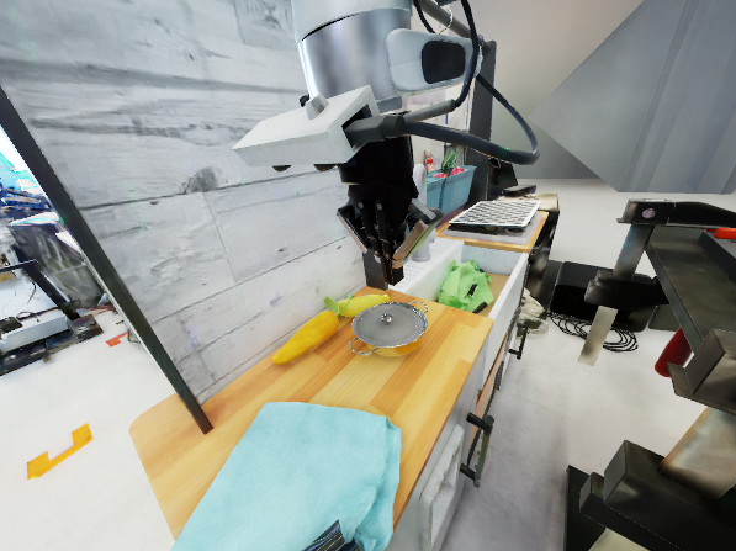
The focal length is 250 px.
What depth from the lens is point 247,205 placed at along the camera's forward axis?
304 millimetres

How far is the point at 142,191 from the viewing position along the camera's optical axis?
0.750ft

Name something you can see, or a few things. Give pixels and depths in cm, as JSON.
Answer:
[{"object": "silver pot", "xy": [381, 350], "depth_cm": 32.7}, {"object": "yellow carrot", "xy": [301, 345], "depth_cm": 34.7}, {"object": "silver lid", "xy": [386, 327], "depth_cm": 34.2}, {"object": "green cloth", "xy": [460, 291], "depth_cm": 58.0}]

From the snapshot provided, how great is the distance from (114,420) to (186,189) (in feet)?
4.03

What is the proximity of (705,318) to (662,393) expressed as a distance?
3.552 feet

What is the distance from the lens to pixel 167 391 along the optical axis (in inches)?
41.78

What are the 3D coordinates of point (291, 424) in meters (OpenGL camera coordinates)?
(-0.077, -0.150, -0.252)

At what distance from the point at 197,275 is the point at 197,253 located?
24 mm

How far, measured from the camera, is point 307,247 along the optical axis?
38.5cm

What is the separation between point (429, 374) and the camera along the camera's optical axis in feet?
1.00

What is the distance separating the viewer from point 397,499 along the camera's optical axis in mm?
200

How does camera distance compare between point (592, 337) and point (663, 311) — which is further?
point (663, 311)

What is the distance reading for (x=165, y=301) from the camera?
25.8 centimetres

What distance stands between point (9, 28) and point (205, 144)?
115 mm

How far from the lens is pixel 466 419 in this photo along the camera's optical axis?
416 mm

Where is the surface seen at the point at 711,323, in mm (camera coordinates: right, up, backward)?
(221, -31, -155)

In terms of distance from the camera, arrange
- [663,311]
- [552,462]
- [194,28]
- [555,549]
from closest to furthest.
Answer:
[194,28]
[555,549]
[552,462]
[663,311]

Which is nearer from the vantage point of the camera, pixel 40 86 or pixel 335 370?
pixel 40 86
